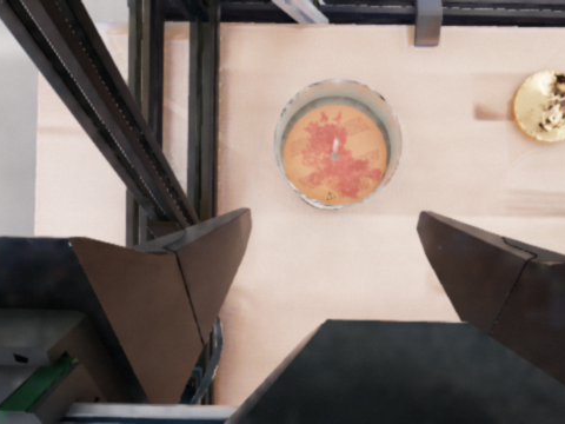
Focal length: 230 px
The image puts the orange candle near (x=311, y=99) at a depth of 0.15 m.
The image puts the gold candle stick holder near (x=547, y=105) at a depth of 0.17 m.
The image puts the spot at (x=274, y=190) at a depth of 0.23 m.
The image puts the spot at (x=365, y=145) at a depth of 0.15 m.
The image puts the spot at (x=412, y=283) at a depth of 0.21 m.
The image puts the spot at (x=499, y=127) at a depth of 0.19 m.
When the spot at (x=155, y=178) and the spot at (x=449, y=191) are compared by camera distance, the farther is the spot at (x=449, y=191).
The spot at (x=563, y=240) lies at roughly 0.18 m from the camera.
